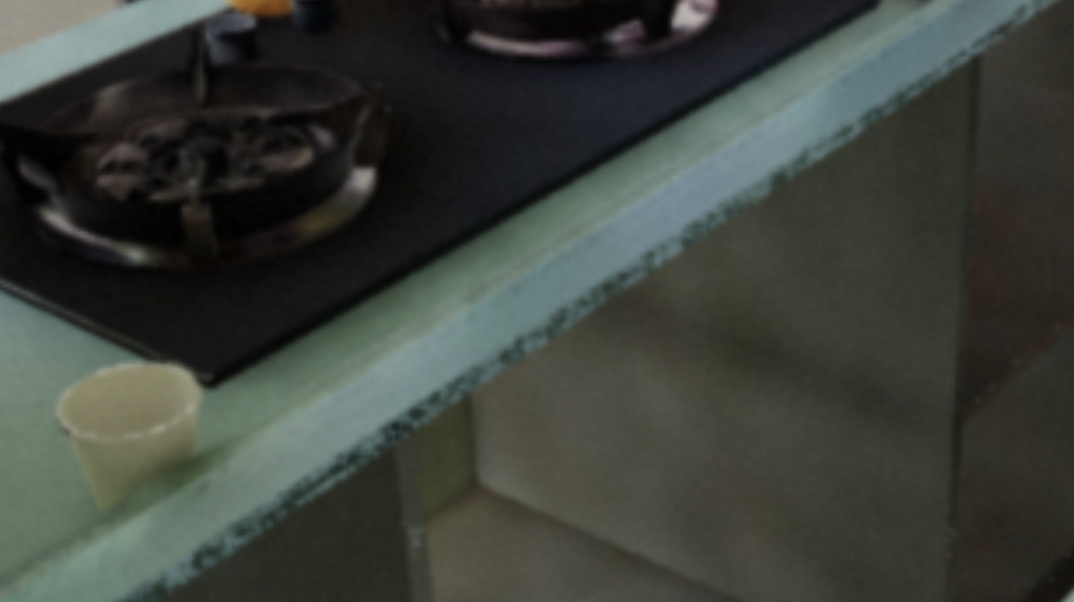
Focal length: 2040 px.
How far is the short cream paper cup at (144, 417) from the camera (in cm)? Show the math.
Physical size ≈ 7.3 cm
Edges: (77, 451), (202, 389)
Apparent size = √((202 - 77)² + (451 - 389)²) = 140 px
Depth = focal length · physical size / apparent size = 2040 · 7.3 / 140 = 106.4 cm
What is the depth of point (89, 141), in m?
1.408
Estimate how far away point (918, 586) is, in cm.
200.4
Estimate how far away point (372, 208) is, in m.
1.419
